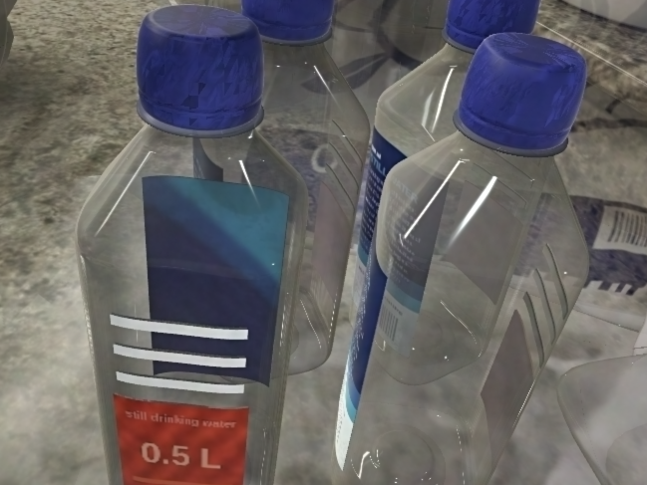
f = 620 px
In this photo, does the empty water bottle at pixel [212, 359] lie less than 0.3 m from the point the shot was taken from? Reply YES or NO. YES
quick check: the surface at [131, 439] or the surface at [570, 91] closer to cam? the surface at [570, 91]
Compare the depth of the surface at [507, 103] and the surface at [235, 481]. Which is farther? the surface at [235, 481]
